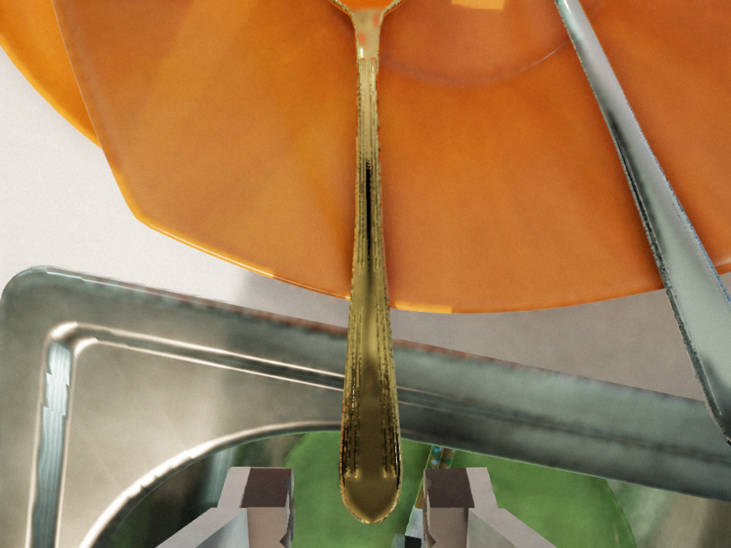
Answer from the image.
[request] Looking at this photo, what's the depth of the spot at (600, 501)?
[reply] The spot at (600, 501) has a depth from the camera of 44.0 cm.
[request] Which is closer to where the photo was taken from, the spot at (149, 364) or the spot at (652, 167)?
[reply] Between the spot at (149, 364) and the spot at (652, 167), the one closer to the camera is the spot at (652, 167).
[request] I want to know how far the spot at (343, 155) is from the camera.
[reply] The image puts the spot at (343, 155) at a depth of 19.5 cm.
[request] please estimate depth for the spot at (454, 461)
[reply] The camera sees the spot at (454, 461) at a depth of 43.7 cm.
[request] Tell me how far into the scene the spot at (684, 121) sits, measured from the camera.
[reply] In camera coordinates, the spot at (684, 121) has a depth of 18.6 cm.
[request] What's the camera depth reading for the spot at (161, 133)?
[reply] The distance between the lens and the spot at (161, 133) is 17.3 cm.
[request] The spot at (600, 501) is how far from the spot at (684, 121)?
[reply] The spot at (600, 501) lies at a distance from the spot at (684, 121) of about 31.5 cm.
